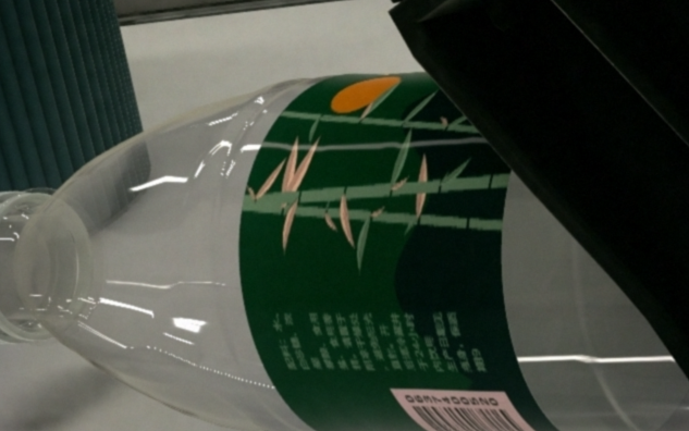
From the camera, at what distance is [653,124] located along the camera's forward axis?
0.299m

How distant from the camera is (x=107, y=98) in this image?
0.605 metres

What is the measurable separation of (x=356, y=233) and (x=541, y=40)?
0.054 meters

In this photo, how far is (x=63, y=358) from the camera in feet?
1.626

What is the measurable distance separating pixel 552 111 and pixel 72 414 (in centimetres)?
18.3

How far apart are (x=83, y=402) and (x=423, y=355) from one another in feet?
0.460

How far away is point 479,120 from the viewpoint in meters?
0.298

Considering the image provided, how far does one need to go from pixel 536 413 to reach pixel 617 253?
0.143ft

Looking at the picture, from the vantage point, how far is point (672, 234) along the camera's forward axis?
0.302 metres

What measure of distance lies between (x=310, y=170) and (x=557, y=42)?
6.4 centimetres

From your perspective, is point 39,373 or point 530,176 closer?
point 530,176

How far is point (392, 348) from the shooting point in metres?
0.345

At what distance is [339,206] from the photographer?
1.145ft

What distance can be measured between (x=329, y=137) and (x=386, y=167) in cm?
1.6

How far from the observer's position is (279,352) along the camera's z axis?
362 mm

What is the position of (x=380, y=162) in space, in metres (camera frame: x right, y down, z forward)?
(0.006, -0.008, 0.347)

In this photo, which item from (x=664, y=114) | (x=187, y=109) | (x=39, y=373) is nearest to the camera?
(x=664, y=114)

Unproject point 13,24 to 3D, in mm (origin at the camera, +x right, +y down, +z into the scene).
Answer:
(-87, -50, 568)

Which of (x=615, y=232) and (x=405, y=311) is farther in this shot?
(x=405, y=311)

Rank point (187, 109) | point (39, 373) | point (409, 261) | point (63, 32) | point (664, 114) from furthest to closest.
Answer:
point (187, 109) > point (63, 32) > point (39, 373) > point (409, 261) > point (664, 114)

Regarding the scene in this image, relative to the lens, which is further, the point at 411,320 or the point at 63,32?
the point at 63,32

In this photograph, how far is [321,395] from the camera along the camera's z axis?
0.363m

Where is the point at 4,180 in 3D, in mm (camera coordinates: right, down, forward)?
(-90, -9, 570)
